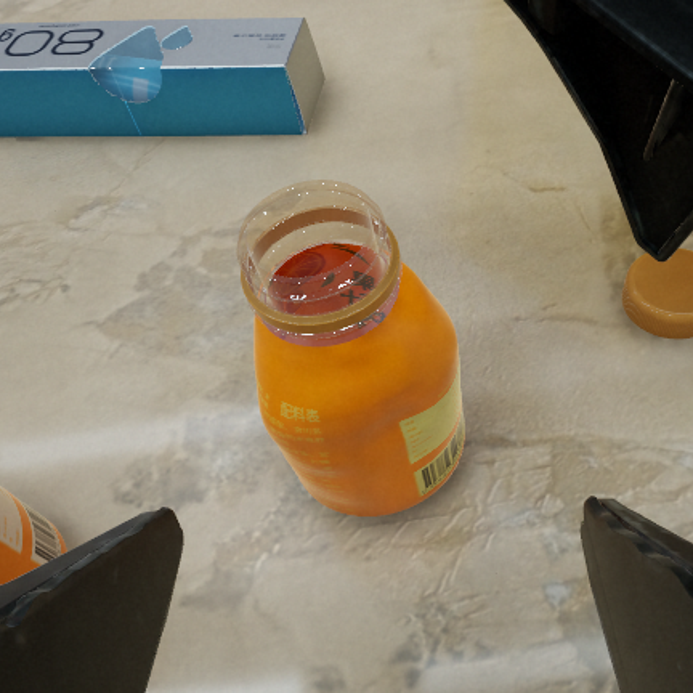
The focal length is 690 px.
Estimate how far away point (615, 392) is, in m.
0.266
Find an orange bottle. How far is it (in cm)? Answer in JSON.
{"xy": [345, 356], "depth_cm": 17.7}
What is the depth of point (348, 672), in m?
0.216
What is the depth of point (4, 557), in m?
0.205
